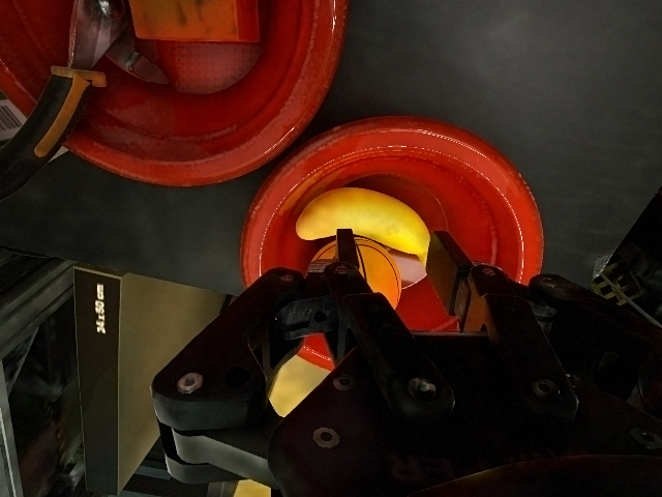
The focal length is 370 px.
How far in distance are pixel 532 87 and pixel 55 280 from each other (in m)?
0.417

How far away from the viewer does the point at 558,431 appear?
70 millimetres

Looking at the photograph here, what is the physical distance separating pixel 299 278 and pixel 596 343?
0.293ft

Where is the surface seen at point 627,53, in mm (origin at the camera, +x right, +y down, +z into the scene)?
(163, -107, 202)

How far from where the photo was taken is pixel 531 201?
18.9cm

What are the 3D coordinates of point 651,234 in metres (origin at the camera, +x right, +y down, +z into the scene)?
(0.504, -0.022, 0.576)

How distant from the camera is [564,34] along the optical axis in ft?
0.650

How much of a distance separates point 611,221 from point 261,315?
26.0cm

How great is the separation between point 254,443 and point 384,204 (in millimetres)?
166

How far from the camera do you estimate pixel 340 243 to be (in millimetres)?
149

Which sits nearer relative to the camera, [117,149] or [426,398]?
[426,398]

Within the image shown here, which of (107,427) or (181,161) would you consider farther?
(107,427)

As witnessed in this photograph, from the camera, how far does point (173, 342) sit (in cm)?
56.7

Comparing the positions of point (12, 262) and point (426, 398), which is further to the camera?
point (12, 262)

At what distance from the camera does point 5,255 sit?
332 millimetres

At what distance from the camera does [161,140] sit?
7.71 inches

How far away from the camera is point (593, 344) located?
107 mm
